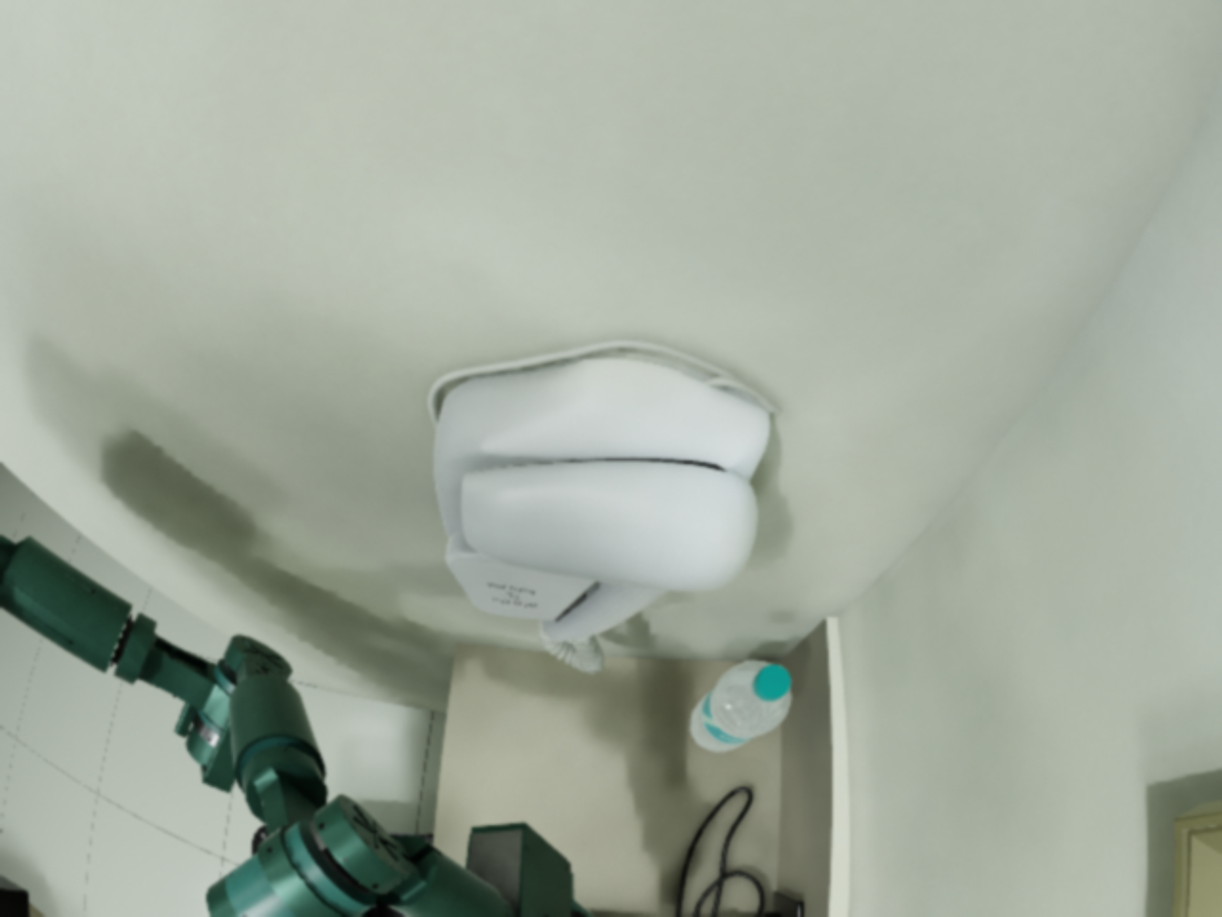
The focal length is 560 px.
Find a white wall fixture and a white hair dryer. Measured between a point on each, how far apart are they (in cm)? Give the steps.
White wall fixture: at (501, 423), depth ≈ 26.9 cm
White hair dryer: at (634, 541), depth ≈ 25.7 cm
Difference in the image plane ≈ 8.5 cm
Depth difference = 26.9 - 25.7 = 1.2 cm
Total distance = √(difference in the image plane² + depth difference²) = √(8.5² + 1.2²) = 8.6 cm
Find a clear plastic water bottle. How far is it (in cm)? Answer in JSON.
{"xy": [716, 721], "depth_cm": 52.3}
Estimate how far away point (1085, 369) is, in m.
0.22
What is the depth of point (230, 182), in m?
0.19
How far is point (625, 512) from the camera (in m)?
0.26
